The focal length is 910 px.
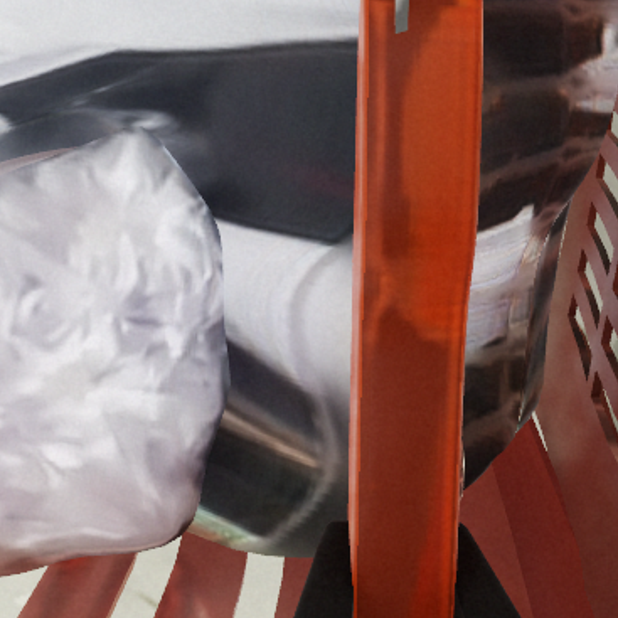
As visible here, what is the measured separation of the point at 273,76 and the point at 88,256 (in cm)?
7.1

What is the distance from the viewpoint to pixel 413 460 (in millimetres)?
104

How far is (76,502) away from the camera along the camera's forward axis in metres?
0.267

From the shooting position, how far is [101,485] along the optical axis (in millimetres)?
261

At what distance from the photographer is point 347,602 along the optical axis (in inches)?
4.31

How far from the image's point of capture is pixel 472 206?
3.51 inches

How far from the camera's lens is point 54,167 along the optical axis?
241 mm

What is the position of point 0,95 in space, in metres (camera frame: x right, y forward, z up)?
(-0.082, 0.238, 0.057)

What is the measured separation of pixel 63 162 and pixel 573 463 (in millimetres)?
200

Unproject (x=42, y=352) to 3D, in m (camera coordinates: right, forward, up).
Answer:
(-0.071, 0.250, -0.011)

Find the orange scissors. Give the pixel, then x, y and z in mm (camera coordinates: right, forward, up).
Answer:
(406,9), at (9, 83, 28)

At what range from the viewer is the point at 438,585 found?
0.368ft

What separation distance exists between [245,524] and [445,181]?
218mm

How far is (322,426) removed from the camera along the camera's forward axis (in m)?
0.260
